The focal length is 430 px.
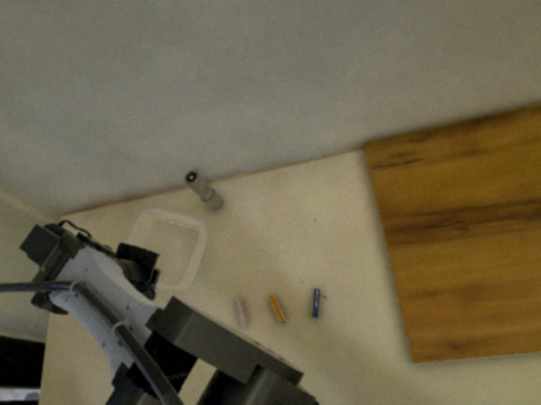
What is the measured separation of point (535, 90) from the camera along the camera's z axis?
2.113 feet

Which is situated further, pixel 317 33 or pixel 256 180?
pixel 256 180

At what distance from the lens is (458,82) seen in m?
0.607

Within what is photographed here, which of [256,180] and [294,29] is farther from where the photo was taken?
[256,180]

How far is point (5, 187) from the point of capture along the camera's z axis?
0.728m

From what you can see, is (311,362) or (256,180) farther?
(256,180)

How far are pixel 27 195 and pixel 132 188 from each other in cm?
19.4

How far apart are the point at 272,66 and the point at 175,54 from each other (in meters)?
0.121

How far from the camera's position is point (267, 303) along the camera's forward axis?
669 mm

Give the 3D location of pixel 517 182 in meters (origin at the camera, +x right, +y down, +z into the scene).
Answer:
(0.351, -0.028, 0.633)

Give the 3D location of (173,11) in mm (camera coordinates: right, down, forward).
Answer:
(-103, -202, 445)

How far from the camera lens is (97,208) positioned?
828 mm

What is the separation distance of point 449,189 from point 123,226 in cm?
56.7

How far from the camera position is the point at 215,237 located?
2.416 feet

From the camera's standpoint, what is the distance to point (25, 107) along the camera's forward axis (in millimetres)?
549

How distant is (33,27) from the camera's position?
17.31 inches

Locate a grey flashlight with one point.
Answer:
[210,192]

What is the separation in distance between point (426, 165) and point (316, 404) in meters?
0.459
